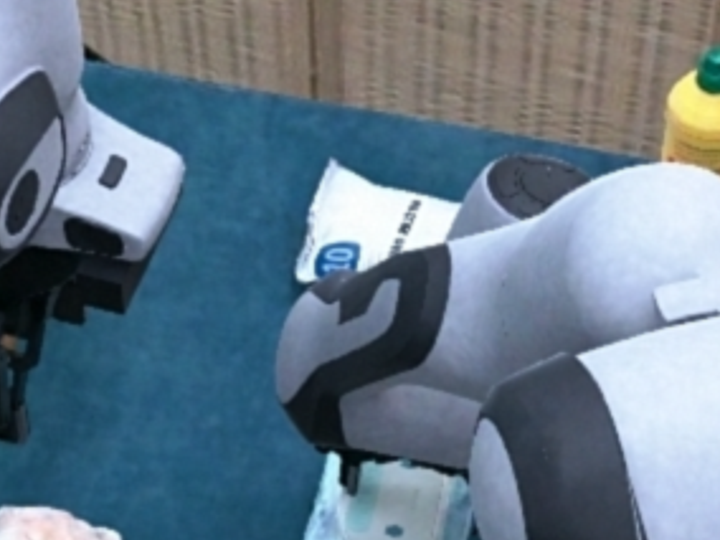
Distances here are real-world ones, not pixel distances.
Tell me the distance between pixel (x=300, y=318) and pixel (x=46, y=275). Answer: 0.14 m.
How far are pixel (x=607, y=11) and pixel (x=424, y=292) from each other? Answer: 1.41 m.
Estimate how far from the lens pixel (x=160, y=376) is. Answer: 1.69 m.
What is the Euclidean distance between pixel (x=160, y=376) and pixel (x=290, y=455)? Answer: 0.12 m.
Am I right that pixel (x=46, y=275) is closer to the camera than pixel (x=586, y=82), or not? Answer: Yes.
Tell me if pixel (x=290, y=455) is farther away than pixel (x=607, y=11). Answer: No.
